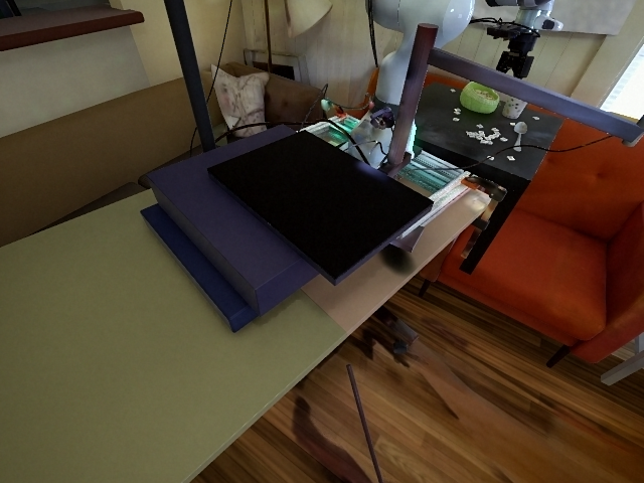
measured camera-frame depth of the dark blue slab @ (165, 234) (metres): 0.62
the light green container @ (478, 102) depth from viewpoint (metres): 1.19
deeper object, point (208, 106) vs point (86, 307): point (208, 106)
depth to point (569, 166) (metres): 1.37
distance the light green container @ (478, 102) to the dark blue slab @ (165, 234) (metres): 1.20
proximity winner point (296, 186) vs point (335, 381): point (296, 186)
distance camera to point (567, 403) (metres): 1.33
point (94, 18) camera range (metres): 1.35
